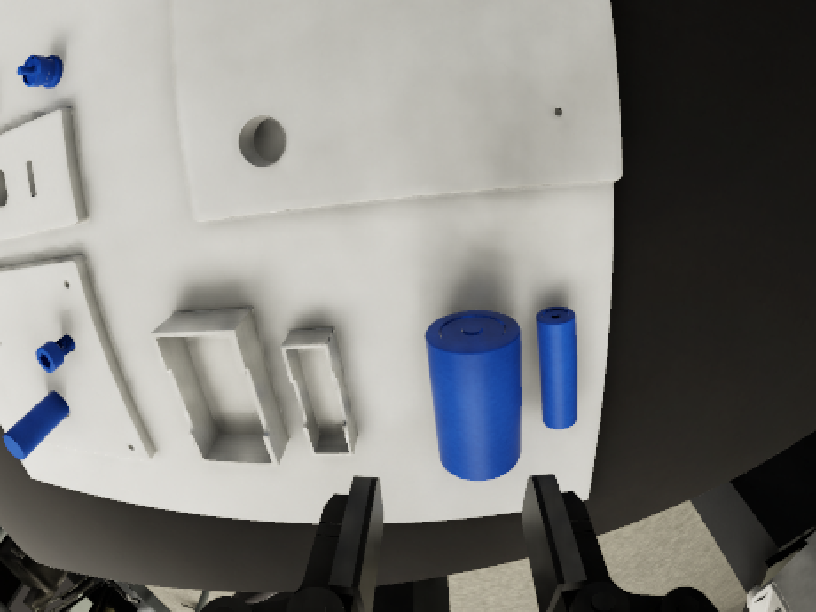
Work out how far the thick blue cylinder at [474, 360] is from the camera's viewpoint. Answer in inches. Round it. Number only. 5
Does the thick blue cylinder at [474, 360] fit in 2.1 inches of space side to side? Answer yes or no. Yes.
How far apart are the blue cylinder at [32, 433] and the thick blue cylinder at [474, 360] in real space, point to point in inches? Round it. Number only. 9
